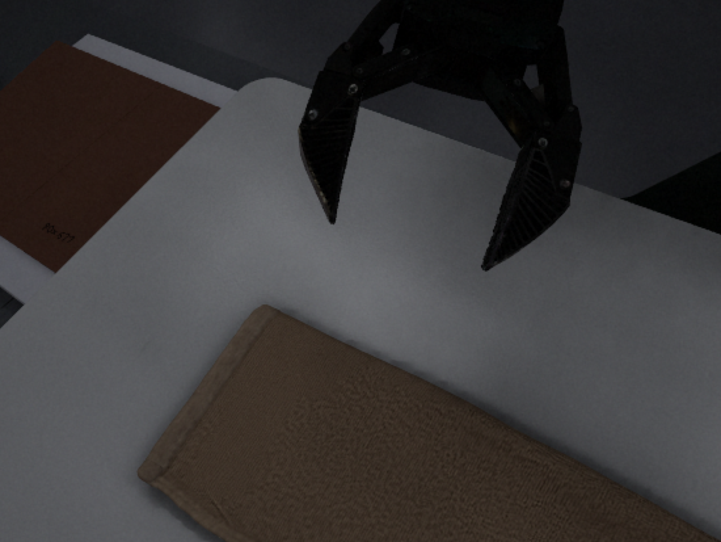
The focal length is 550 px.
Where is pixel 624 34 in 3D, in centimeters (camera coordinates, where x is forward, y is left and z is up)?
(183.9, -80.1, 71.9)

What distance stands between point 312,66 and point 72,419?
1.660 meters

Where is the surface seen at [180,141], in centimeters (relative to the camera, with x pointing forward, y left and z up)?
(157.9, 52.3, 37.4)

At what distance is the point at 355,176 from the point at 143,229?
214 millimetres

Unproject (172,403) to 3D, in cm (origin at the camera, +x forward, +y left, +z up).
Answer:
(42.4, 15.1, -10.6)

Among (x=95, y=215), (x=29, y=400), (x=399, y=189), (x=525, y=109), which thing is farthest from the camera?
(x=95, y=215)

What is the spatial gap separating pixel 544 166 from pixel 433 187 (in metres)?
0.234

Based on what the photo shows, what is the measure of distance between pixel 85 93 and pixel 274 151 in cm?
146.8

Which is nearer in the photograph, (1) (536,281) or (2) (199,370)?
(2) (199,370)

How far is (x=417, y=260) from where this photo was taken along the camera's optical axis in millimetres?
487

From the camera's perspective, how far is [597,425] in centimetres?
40.1

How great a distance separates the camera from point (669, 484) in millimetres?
377

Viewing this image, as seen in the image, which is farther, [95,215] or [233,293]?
[95,215]

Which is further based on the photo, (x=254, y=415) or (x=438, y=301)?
(x=438, y=301)

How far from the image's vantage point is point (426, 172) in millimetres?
542

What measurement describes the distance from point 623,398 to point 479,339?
10.6cm

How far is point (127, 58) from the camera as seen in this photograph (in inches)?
71.74

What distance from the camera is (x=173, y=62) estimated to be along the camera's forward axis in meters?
1.946

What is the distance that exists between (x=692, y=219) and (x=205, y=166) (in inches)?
35.72

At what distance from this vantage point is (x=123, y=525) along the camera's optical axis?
37.4 cm

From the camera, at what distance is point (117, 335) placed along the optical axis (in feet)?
1.515

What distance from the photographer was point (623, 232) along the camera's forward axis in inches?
19.29

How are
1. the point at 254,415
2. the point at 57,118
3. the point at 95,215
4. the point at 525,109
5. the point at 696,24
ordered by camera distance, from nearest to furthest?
the point at 525,109 → the point at 254,415 → the point at 95,215 → the point at 57,118 → the point at 696,24
